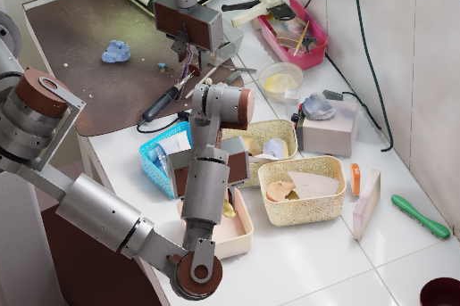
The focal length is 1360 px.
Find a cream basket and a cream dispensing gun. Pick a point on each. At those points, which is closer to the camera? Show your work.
Cream basket: pixel (304, 210), depth ≈ 276.5 cm
Cream dispensing gun: pixel (269, 3), depth ≈ 313.4 cm
Compare the depths: 276.5 < 313.4
Closer: cream basket
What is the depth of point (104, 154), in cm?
296.0
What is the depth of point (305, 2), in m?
3.183
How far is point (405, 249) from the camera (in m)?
2.742
